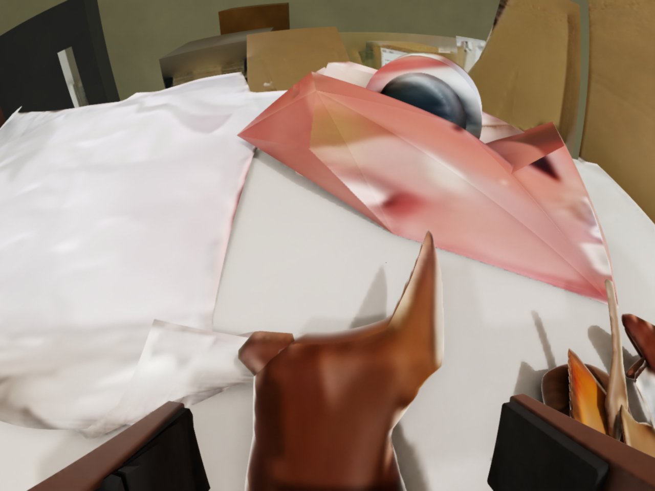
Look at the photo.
**Between the red angular holder at pixel <348, 140> and the point at <347, 155>, what's the distance in mm? Just the number.**
9

**Out of the point at <224, 119> and the point at <114, 228>, which is closer in?**
point at <114, 228>

**Which is farther away in this picture, the red angular holder at pixel <348, 140> or the point at <406, 306>?**
red angular holder at pixel <348, 140>

**What's the distance from my viewpoint to the point at <288, 435> in mm? Just the number.**
76

**Now find how far the point at <224, 119> is from the point at <114, 228>. Report lengths in mm. Just the number.**
178

